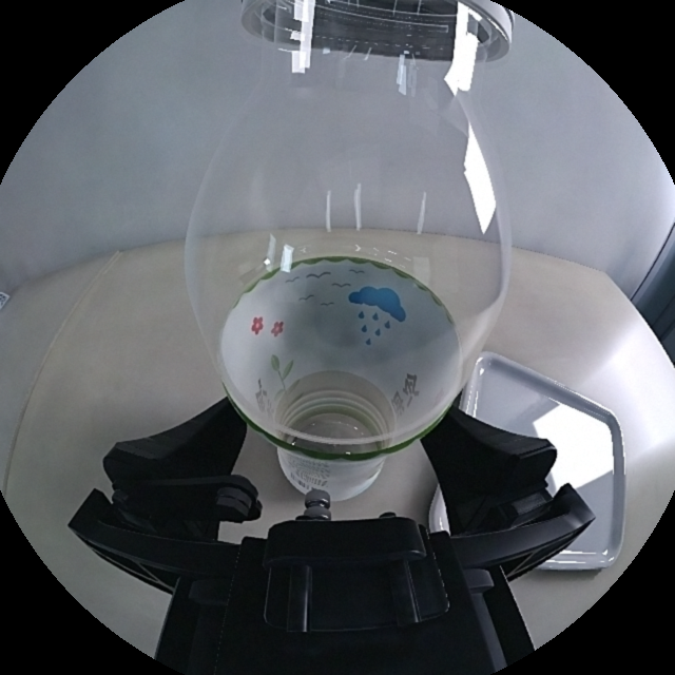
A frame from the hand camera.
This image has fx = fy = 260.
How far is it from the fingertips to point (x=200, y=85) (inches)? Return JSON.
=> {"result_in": 17.7}
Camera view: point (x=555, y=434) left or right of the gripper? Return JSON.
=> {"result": "right"}
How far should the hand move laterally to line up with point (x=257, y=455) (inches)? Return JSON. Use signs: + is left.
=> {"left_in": 2.2}
